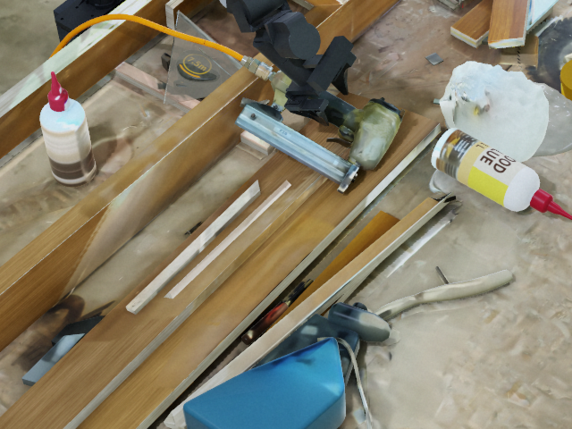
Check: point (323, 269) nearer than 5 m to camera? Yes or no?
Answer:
yes
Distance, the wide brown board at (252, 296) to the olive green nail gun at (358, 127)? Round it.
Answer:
0.4 m
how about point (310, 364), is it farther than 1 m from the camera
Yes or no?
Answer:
yes
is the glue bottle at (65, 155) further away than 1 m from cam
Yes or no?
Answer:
yes
